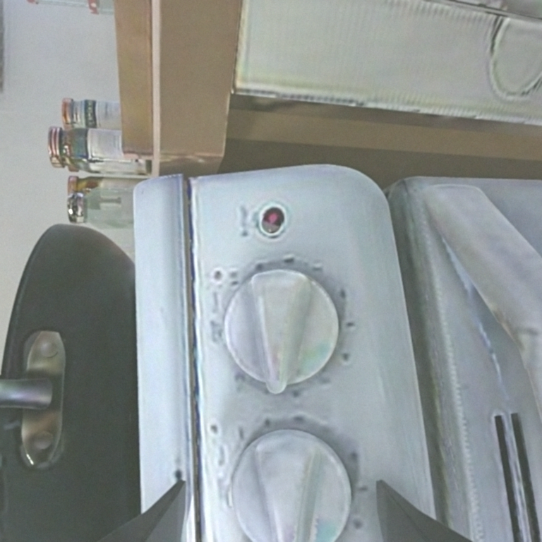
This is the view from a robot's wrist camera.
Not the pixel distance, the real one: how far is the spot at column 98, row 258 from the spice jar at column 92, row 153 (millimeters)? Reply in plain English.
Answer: I get 244 mm.
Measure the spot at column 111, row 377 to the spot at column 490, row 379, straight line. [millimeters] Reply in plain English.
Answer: roughly 199 mm
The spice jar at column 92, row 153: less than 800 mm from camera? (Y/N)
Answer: Y.
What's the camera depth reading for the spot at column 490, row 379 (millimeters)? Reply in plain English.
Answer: Somewhere near 197 mm.
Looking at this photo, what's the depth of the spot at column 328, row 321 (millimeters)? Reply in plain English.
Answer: Maybe 175 mm.
